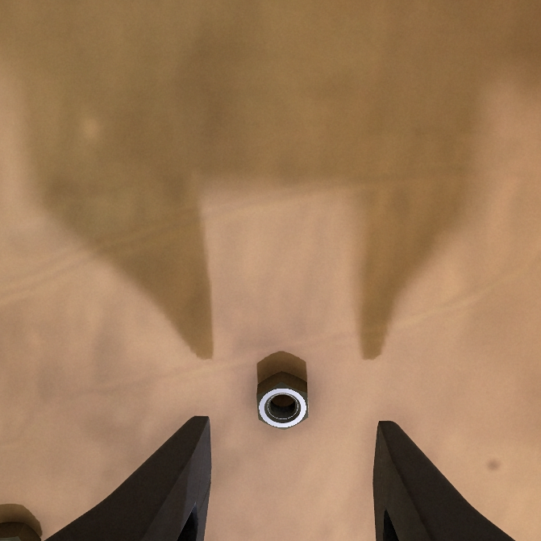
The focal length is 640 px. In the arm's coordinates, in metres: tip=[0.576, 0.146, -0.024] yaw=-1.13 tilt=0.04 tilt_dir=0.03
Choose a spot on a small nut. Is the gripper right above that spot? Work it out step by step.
Small nut: pixel (280, 418)
Where the gripper would land: (294, 391)
Gap right in the picture ≈ -0.003 m
Gap up in the picture ≈ -0.003 m
Picture right, in the arm's axes = (cos(yaw), sin(yaw)) = (cos(-1.13), sin(-1.13)) = (0.427, -0.904)
Picture up, in the arm's axes = (-sin(yaw), cos(yaw)) = (0.904, 0.427)
Move = gap right × picture right + gap up × picture up = -0.003 × (0.427, -0.904) + (-0.003) × (0.904, 0.427) = (-0.004, 0.001) m
Target = tip + move = (0.576, 0.146) + (-0.004, 0.001) = (0.572, 0.147) m
Distance to move = √((-0.004)² + 0.001²) = 0.004 m
Lined up (within 0.02 m)? 0.004 < 0.02, so yes
